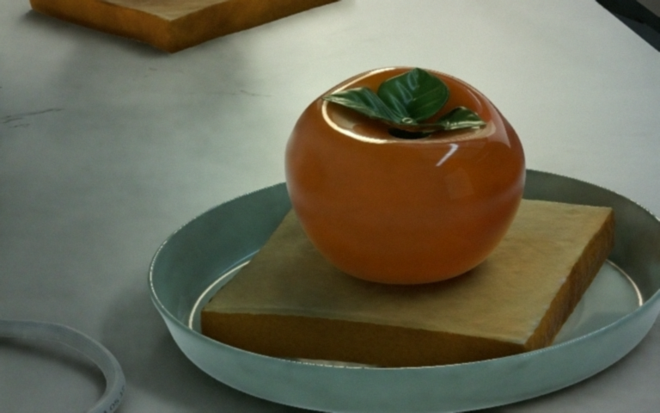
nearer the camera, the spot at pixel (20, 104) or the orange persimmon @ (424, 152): the orange persimmon @ (424, 152)
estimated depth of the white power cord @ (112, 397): 34 inches
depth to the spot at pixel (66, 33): 49 inches
